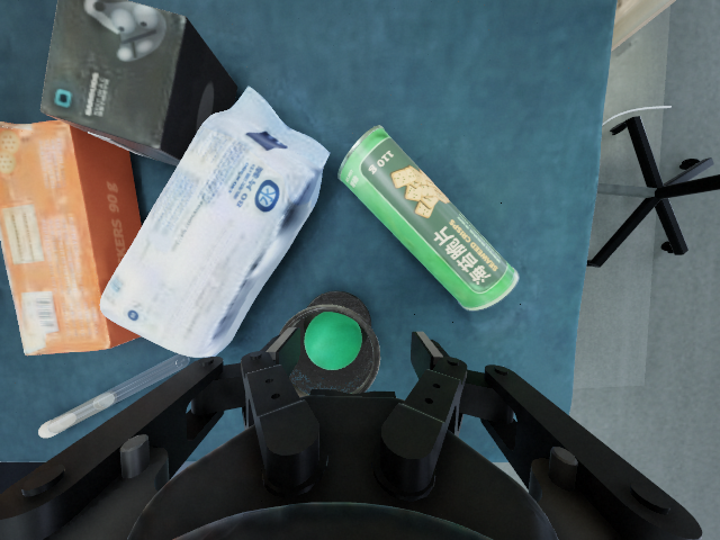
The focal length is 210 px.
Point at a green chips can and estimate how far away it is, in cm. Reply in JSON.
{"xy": [464, 267], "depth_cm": 20.2}
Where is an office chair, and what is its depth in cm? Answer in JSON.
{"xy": [662, 191], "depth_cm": 83.5}
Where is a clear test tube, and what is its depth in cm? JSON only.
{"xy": [156, 371], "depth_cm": 25.6}
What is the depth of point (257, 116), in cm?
20.4
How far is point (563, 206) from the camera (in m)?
0.259
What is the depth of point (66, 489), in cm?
4.3
